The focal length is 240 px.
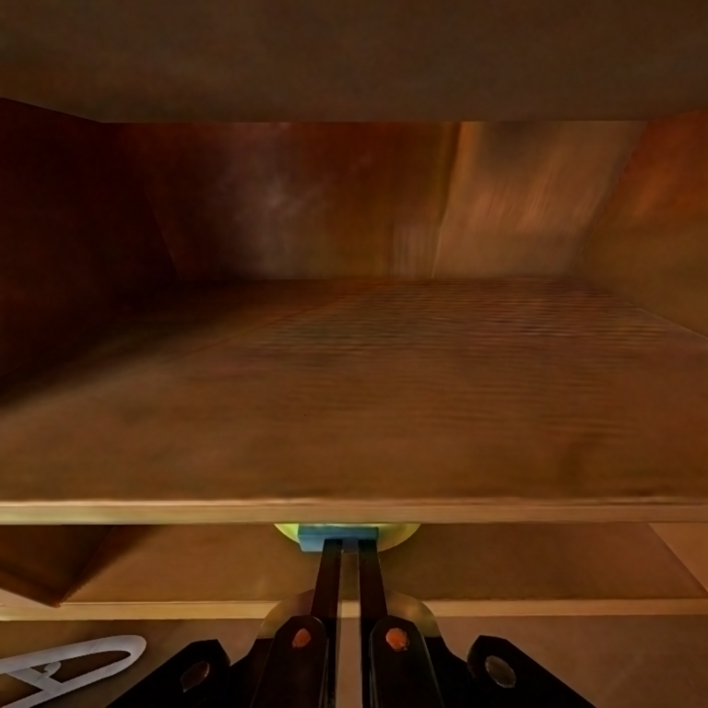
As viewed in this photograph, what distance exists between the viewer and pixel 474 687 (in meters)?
0.045

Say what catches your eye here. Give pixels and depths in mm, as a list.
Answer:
- white clothes hanger (137, 645): 172 mm

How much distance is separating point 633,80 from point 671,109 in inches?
2.29

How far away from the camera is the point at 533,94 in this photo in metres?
0.081

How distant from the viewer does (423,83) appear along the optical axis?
0.235 feet

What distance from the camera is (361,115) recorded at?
0.346 ft

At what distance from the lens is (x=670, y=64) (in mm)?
60

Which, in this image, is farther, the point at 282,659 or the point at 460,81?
the point at 460,81

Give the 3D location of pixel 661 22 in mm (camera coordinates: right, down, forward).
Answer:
(56, -60, 45)

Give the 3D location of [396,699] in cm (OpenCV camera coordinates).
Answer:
(0.7, 5.9, 4.2)

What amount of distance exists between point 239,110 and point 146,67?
0.144 feet

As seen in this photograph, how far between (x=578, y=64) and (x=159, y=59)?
10.1 centimetres

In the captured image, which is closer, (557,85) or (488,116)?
(557,85)

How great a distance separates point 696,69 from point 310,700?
0.544 feet

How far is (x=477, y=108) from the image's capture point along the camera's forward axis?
9.6 cm

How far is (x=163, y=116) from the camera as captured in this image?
0.346ft

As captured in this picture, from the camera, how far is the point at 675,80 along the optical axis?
0.070 m

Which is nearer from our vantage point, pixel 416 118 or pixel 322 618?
pixel 322 618
